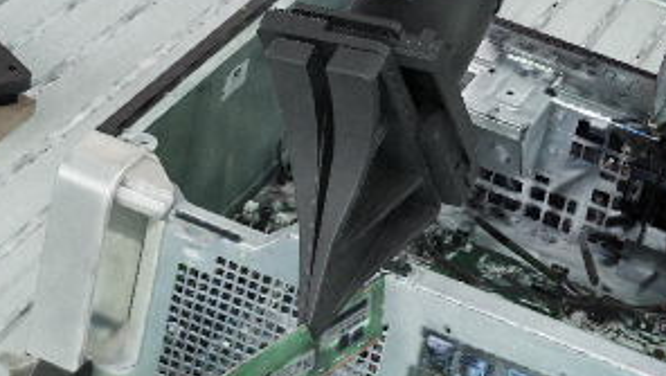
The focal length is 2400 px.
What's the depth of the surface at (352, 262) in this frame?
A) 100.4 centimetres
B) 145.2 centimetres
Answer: A
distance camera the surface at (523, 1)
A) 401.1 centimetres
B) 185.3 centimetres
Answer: B
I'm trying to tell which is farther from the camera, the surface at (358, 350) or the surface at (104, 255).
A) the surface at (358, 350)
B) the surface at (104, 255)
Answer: B
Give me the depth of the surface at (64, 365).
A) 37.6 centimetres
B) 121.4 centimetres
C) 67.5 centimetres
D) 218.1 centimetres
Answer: B
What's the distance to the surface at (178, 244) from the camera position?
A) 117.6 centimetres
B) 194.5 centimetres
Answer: A
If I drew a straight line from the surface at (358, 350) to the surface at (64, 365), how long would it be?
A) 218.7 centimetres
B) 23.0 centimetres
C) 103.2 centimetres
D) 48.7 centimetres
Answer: B
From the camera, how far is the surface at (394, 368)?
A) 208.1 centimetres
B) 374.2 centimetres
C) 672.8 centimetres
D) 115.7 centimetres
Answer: D
